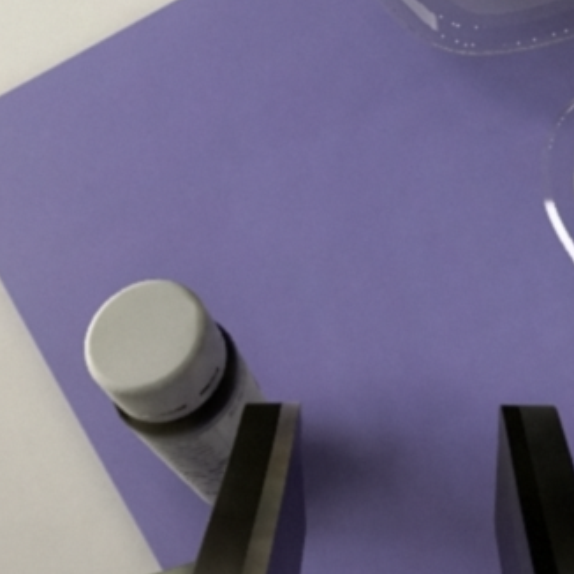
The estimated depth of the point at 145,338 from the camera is 5.4 inches.
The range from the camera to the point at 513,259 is 8.6 inches.
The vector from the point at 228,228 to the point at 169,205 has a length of 0.8 inches.
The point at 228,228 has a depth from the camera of 9.5 inches.
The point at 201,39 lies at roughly 11.0 inches from the camera.
